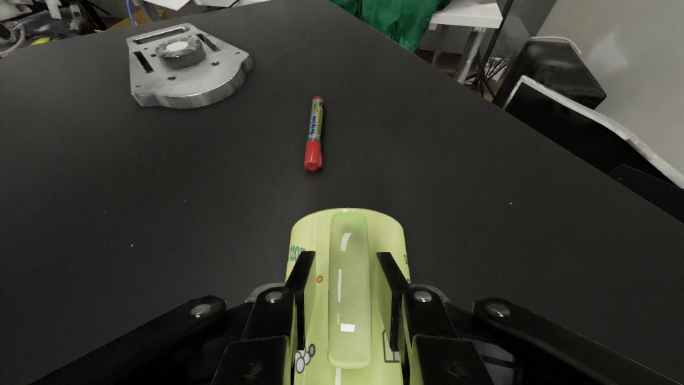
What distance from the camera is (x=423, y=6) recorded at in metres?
0.620

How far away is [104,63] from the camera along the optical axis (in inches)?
17.33

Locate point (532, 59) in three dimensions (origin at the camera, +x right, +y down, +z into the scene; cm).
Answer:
(81.3, -56.7, 100.8)

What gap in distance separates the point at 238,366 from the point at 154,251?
246 millimetres

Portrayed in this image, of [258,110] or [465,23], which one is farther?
[465,23]

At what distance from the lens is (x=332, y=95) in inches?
14.61

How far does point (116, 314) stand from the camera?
19.3cm

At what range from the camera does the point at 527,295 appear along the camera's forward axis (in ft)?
0.650

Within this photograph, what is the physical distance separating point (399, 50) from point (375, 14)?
27.4cm

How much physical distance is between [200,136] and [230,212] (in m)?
0.142

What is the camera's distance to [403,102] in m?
0.358

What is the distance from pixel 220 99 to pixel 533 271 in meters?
0.445

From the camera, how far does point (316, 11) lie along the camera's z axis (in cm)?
58.2

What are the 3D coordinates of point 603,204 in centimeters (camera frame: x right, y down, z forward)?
(27.6, 1.3, 24.9)

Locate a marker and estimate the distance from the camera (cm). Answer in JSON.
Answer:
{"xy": [316, 113], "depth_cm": 31.5}

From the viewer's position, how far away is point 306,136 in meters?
0.316

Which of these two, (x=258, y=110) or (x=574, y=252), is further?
(x=258, y=110)

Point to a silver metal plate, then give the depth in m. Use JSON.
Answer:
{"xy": [159, 84], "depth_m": 0.358}
